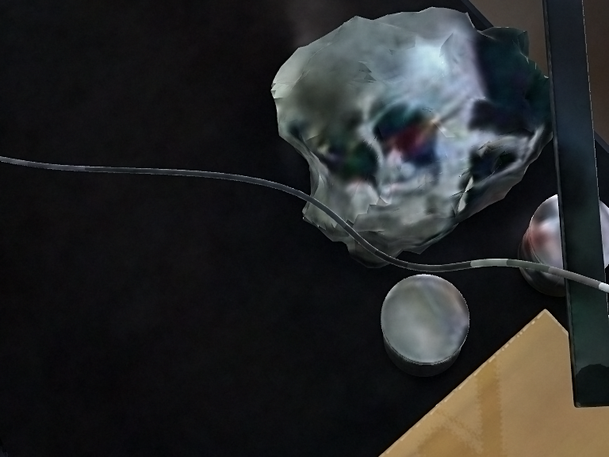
Please compute the straight-line distance between pixel column 496, row 387 and the crumpled plastic bag at column 460, row 135. Tell me briefly. -> About 0.64 meters.
What distance is pixel column 145, row 325 from the camera at? Answer in a sentence. -> It's 2.13 meters away.
What's the camera's distance to the crumpled plastic bag at column 460, row 135? Tell me briefly. -> Estimated at 1.88 meters.
What is the depth value of pixel column 332, row 6? Answer in a sentence. -> That's 2.21 meters.
